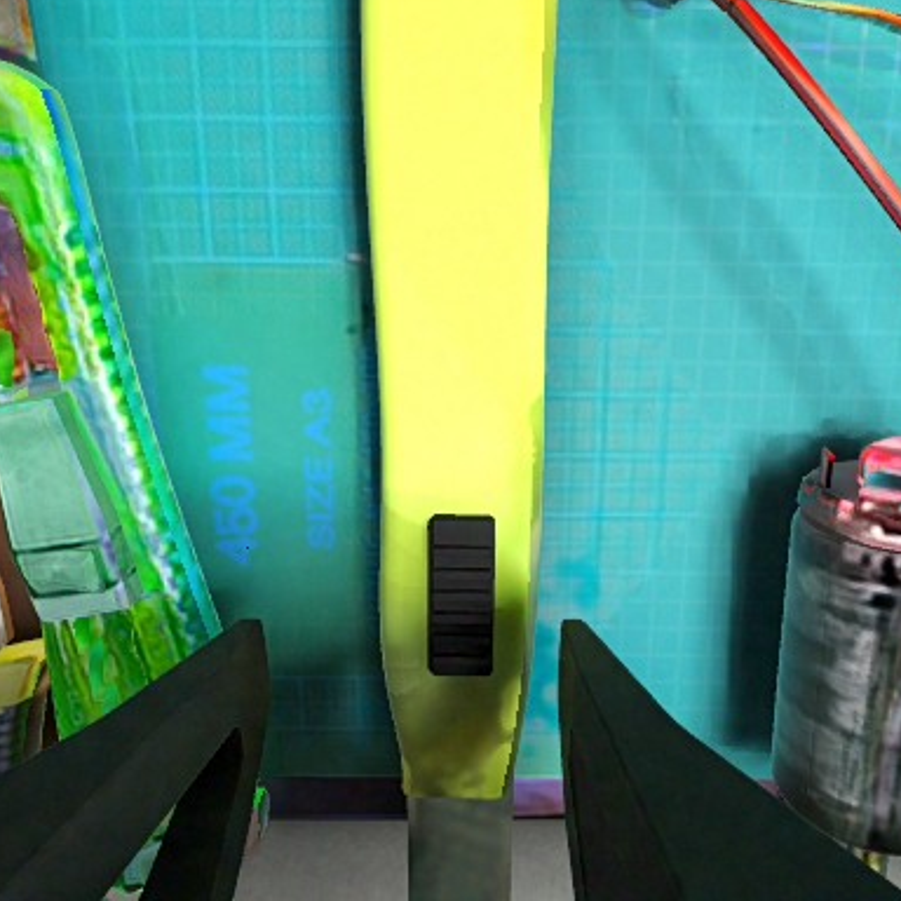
Could you tell me the side and height adjustment to line the gripper up with the large green utility knife near (24, 217) in cm? Format: JSON Positive means right and up.
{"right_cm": -5.1, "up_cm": 5.6}
Could you tell me the side and height adjustment to line the gripper up with the yellow utility knife near (484, 348) in cm? Format: JSON Positive means right and up.
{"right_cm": 1.0, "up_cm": 3.8}
Could you tell me the side and height adjustment to line the gripper up with the surface at (580, 57) in cm? Format: JSON Use signs: + is right and up.
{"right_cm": 2.4, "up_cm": 7.4}
